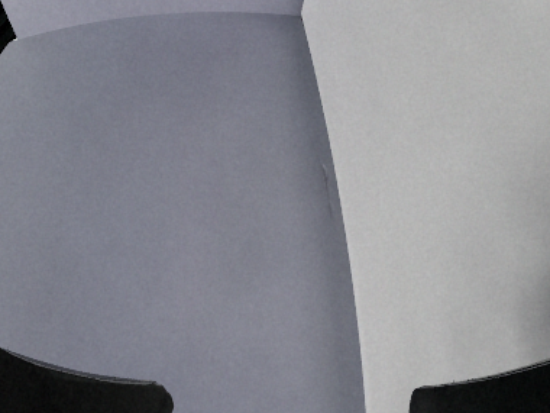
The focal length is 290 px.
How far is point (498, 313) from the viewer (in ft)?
0.411

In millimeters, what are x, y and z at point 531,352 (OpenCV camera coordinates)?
(130, 79, 96)

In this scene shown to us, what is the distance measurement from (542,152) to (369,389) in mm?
305

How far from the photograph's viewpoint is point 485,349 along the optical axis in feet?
0.428

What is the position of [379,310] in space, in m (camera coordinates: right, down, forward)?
(0.108, 0.110, 0.279)

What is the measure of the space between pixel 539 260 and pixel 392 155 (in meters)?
0.171

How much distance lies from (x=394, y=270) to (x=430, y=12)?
0.225m

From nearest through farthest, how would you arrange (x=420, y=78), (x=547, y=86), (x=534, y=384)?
(x=534, y=384), (x=547, y=86), (x=420, y=78)

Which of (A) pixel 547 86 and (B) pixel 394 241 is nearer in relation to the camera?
(A) pixel 547 86

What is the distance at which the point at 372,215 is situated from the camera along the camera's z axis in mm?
300

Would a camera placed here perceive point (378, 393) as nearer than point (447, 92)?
No

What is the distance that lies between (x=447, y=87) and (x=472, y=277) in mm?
128

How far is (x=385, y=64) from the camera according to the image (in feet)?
0.815

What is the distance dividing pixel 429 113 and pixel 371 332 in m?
0.236

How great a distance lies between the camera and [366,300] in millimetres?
312

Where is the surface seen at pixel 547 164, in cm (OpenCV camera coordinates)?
(12.9, -1.7, 9.4)

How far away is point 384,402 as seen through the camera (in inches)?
9.78

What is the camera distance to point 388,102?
9.92 inches

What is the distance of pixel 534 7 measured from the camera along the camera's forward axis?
0.259 ft

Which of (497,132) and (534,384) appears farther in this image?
(497,132)

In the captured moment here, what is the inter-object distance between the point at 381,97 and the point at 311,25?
355 millimetres

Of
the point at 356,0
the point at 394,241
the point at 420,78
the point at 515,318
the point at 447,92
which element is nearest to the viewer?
the point at 515,318

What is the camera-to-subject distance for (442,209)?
0.604ft
